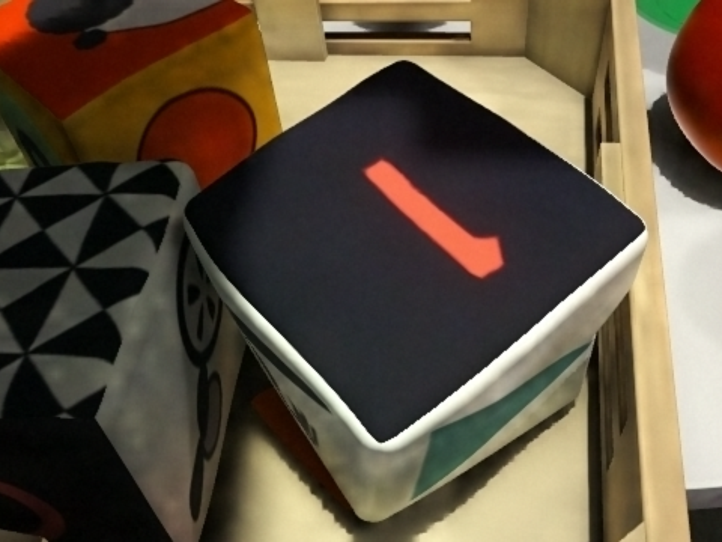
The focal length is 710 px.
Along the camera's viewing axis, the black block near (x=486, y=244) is 15.2 centimeters out.
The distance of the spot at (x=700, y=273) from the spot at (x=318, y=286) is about 16.1 centimeters.
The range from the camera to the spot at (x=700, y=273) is 24.8 centimeters.
